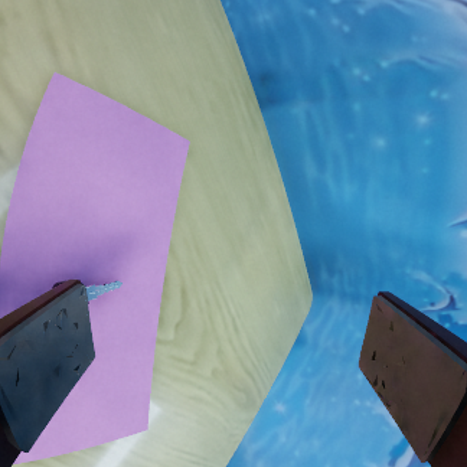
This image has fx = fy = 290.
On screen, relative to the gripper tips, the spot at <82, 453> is lower.
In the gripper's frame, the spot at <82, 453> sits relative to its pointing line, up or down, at 12 centimetres down.
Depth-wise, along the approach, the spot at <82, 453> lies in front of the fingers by 5 centimetres.
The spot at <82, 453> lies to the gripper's left.
